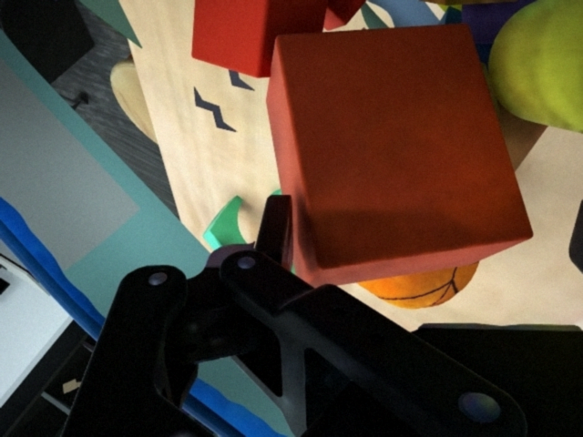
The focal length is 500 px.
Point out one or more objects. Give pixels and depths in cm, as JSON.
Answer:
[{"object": "red square block", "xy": [384, 159], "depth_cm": 14.6}]

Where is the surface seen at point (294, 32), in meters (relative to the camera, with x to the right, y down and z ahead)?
(0.001, -0.064, 0.172)

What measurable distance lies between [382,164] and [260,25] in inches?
2.38

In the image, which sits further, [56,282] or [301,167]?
[56,282]

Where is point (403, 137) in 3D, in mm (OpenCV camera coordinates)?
(33, -24, 149)

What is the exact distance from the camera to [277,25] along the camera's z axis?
164mm

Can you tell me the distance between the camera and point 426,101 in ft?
0.506

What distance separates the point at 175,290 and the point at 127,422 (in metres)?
0.034

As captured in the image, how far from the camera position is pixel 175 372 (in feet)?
0.365

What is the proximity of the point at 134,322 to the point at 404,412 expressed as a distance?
5.0 centimetres

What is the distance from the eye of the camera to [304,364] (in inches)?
3.57

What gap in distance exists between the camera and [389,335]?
81 mm

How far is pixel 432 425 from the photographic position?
68mm

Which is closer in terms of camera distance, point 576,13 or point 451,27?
point 576,13

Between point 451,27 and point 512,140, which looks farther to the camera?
point 512,140

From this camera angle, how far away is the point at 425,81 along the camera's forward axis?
0.156 meters

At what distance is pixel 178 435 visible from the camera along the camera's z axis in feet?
0.225

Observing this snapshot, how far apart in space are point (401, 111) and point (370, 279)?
5.7 centimetres
